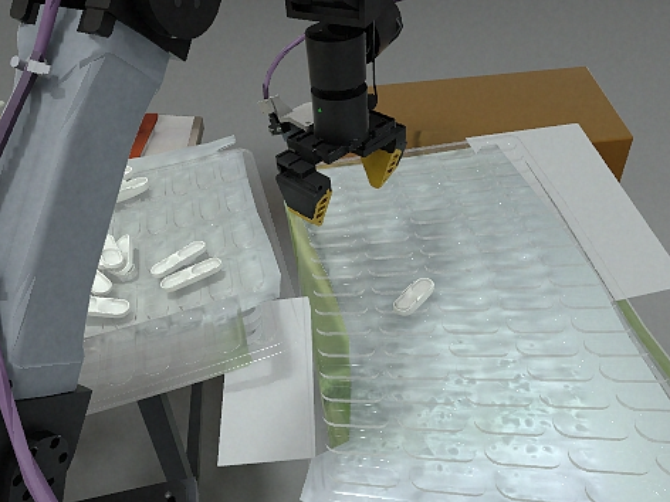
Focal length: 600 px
Is the white insert at (172, 264) nearer than 90 cm to the camera or not?
(a) No
(b) Yes
b
Between pixel (61, 125) and pixel (88, 142), how far is it?
1.6 cm.
How much distance separates the camera from pixel (127, 444)?
(a) 115.7 cm
(b) 59.2 cm
a
Next, the distance between pixel (64, 233) and the white insert at (172, 264).
(a) 32.0 cm
(b) 70.0 cm
a
How far is it from pixel (94, 431) over to pixel (67, 367)?
(a) 203.8 cm
(b) 96.7 cm
(c) 140.3 cm
(d) 295.9 cm
b
